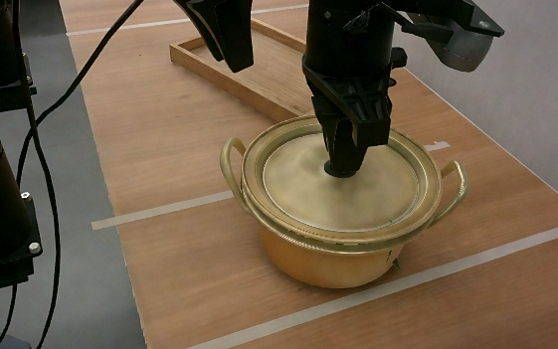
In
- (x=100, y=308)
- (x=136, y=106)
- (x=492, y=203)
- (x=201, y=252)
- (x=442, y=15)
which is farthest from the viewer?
(x=100, y=308)

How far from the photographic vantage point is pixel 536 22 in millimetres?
528

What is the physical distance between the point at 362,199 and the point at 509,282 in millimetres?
163

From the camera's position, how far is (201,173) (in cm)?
55.2

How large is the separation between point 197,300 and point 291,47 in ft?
1.540

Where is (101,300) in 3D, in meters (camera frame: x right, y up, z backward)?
(-0.453, -0.323, -1.304)

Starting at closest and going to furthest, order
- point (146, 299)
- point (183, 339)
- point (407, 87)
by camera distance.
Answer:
1. point (183, 339)
2. point (146, 299)
3. point (407, 87)

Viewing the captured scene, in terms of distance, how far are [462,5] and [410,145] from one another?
0.174 m

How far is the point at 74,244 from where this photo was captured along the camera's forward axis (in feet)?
4.761

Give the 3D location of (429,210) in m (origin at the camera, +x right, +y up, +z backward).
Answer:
(0.117, -0.028, -0.400)

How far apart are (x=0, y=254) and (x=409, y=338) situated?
33.8 centimetres

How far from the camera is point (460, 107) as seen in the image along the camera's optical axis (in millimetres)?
674

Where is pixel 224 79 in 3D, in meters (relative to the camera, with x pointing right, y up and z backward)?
(-0.071, 0.124, -0.675)

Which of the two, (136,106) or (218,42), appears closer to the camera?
(218,42)

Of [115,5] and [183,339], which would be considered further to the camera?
[115,5]

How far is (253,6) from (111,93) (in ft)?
1.194

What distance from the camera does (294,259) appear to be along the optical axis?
1.369 ft

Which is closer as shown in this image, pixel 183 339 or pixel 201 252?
pixel 183 339

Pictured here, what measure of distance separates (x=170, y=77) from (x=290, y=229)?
0.408 meters

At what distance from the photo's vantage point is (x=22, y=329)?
1.228 metres

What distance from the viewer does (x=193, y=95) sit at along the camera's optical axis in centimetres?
67.7

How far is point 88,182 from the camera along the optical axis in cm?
166.2

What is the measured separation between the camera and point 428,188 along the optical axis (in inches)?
16.64
